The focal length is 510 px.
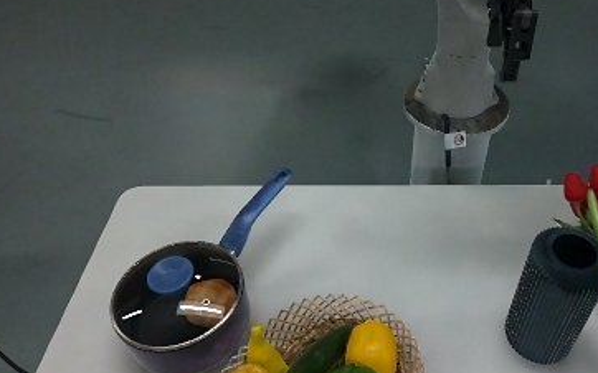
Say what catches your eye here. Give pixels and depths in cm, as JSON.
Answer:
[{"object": "glass pot lid", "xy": [159, 314], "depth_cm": 69.1}, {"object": "dark ribbed vase", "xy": [559, 276], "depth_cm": 55.7}]

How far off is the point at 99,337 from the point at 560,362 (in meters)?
0.653

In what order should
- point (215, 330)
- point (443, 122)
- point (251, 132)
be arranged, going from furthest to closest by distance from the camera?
point (251, 132), point (443, 122), point (215, 330)

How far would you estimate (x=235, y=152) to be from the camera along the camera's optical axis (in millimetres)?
2221

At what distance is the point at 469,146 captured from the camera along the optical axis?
109.9 centimetres

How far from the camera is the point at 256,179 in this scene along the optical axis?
209.3 cm

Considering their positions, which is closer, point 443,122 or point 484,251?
point 484,251

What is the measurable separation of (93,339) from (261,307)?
238mm

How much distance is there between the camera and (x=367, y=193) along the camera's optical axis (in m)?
0.939

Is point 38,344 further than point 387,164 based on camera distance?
No

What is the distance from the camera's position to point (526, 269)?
0.613 m

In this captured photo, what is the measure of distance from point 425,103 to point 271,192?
0.472 meters

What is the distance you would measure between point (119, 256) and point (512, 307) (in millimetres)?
623

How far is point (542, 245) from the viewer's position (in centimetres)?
58.7

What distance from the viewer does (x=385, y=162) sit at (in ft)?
6.850

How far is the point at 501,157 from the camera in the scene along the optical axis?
6.695 ft

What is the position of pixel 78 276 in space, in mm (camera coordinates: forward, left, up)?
(1844, 715, -296)

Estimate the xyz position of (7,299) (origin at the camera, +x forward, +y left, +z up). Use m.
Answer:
(1.810, 0.912, -0.358)
